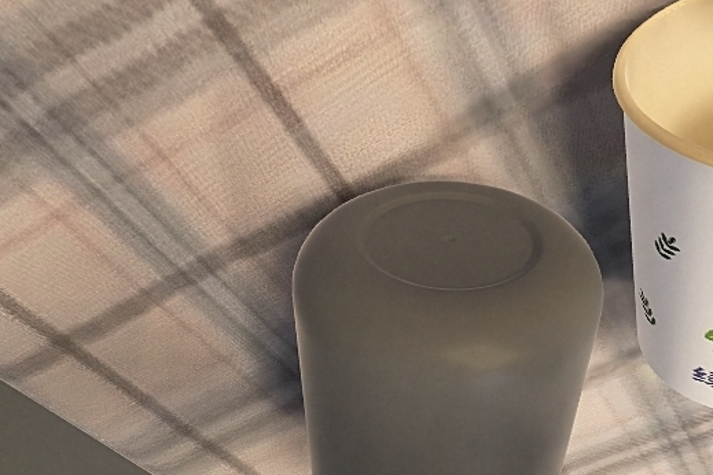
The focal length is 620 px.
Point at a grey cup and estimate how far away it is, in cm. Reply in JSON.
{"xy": [422, 402], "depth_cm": 11.7}
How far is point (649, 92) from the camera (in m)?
0.143
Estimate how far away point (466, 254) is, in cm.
12.9
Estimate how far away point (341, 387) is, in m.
0.124
